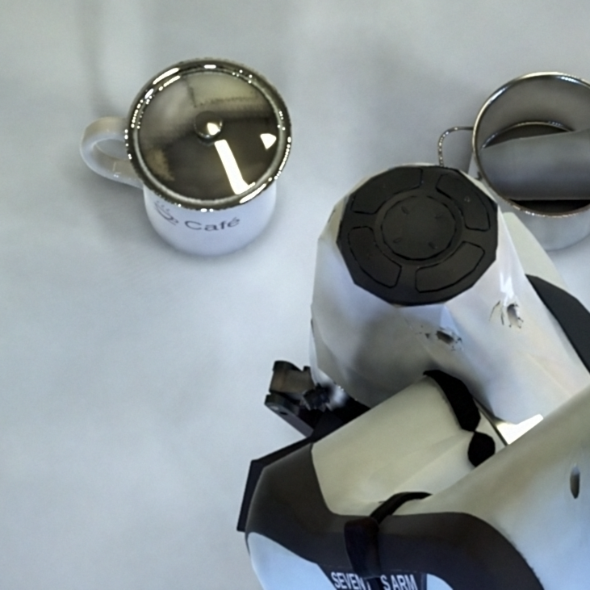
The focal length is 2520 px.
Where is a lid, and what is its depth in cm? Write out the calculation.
Position in the image: (176, 124)
Opposite edges: (124, 134), (291, 134)
Size in pixels = 291 - 124 = 167 px
True size ≈ 9.8 cm
Depth = focal length * true size / size in pixels = 2520 * 9.8 / 167 = 147.9 cm
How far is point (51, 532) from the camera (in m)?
1.48
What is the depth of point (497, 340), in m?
1.07
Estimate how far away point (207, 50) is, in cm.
159.9
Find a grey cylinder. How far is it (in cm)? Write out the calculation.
Position in the image: (522, 162)
Opposite edges: (535, 136), (544, 199)
Size in pixels = sqrt((544 - 535)^2 + (199 - 136)^2) = 64 px
True size ≈ 3.9 cm
Depth = focal length * true size / size in pixels = 2520 * 3.9 / 64 = 153.6 cm
